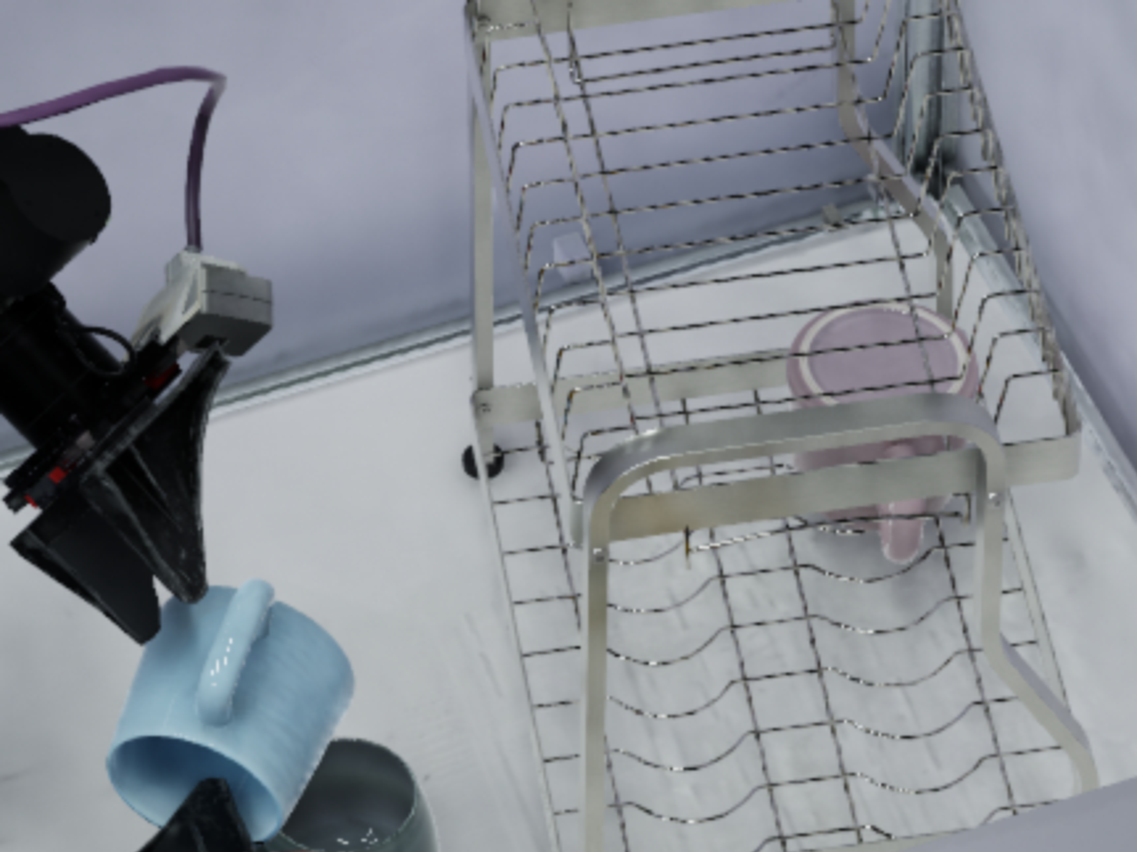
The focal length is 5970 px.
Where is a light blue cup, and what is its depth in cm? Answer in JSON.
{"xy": [199, 702], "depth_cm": 281.2}
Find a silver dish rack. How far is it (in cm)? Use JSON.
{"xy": [856, 423], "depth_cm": 281.6}
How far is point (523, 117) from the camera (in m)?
3.435
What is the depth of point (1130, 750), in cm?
324.4
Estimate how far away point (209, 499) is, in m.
3.353
